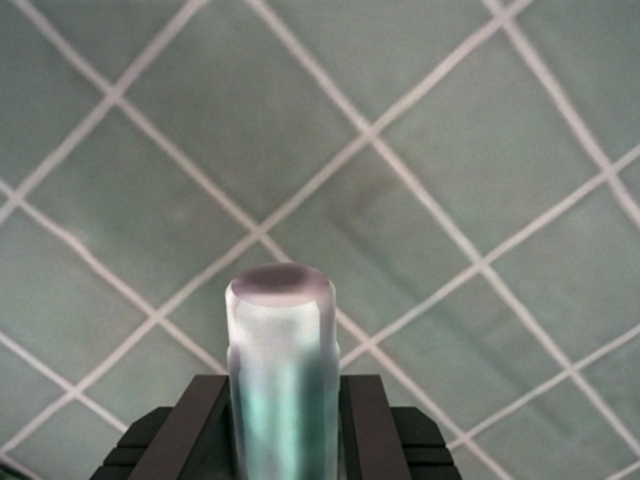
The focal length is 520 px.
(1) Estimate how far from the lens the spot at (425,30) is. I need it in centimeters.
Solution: 11.7 centimeters.
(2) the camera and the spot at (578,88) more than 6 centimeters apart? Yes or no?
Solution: Yes.
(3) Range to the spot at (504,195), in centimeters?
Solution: 13.3 centimeters.
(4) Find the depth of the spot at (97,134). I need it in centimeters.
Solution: 12.7 centimeters.
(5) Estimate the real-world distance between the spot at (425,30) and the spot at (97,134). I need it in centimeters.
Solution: 8.2 centimeters.
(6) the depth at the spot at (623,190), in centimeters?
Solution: 13.2 centimeters.
